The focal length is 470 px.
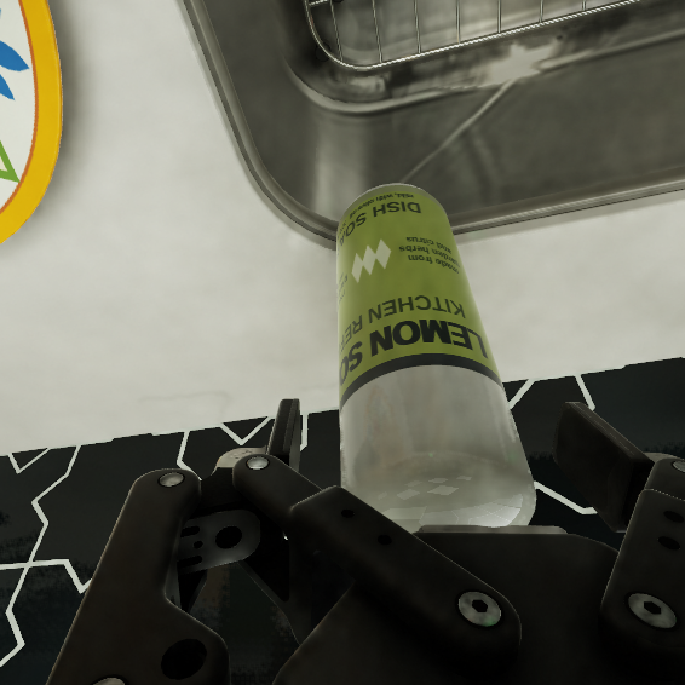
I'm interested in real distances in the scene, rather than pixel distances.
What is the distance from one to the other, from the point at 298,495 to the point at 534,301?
0.258 m

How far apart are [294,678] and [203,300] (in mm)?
264

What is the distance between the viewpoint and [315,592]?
0.296 feet

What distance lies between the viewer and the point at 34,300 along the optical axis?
301 mm

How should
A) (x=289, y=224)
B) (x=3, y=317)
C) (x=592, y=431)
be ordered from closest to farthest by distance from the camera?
(x=592, y=431), (x=289, y=224), (x=3, y=317)

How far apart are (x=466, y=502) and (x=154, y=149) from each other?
216mm

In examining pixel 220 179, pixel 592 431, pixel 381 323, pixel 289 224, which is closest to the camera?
pixel 592 431

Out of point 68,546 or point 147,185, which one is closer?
point 147,185

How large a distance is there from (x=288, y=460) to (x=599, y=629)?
7.1 centimetres

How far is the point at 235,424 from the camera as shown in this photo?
398mm

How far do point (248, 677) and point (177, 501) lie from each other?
0.774ft

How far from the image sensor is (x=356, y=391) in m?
0.164

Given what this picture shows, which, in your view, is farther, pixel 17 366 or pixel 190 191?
pixel 17 366

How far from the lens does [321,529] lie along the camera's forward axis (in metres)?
0.083

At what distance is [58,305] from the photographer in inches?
11.99

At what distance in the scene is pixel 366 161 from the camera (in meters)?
0.366

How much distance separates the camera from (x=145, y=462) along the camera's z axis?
1.280ft

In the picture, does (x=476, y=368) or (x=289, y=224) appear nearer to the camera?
(x=476, y=368)

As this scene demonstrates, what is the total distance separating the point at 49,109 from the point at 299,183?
0.148 m

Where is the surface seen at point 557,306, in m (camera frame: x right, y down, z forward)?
(0.140, -0.023, 0.313)

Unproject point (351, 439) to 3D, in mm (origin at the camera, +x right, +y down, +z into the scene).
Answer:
(3, 32, 154)

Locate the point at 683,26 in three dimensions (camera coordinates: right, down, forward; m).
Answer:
(0.275, -0.256, 0.393)

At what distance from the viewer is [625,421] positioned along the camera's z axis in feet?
1.068
